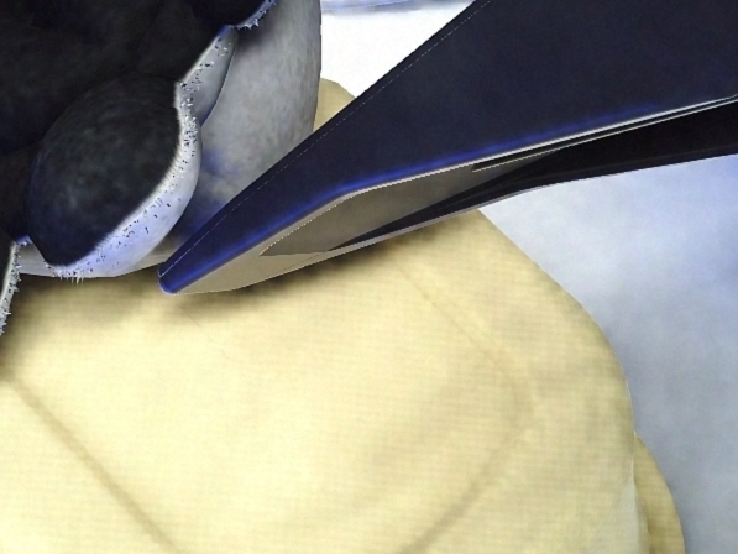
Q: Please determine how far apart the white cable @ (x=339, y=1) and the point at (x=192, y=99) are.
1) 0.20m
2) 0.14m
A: 2
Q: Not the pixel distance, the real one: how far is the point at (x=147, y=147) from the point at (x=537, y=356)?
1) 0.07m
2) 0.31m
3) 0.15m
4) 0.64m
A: 1
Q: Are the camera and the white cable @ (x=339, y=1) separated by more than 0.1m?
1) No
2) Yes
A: 2
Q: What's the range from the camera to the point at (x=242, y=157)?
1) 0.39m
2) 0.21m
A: 2
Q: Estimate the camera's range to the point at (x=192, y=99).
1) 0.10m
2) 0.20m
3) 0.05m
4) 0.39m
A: 2
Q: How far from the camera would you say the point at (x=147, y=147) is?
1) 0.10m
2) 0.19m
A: 2
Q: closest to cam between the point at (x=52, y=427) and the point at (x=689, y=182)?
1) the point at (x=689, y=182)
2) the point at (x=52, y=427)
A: 2
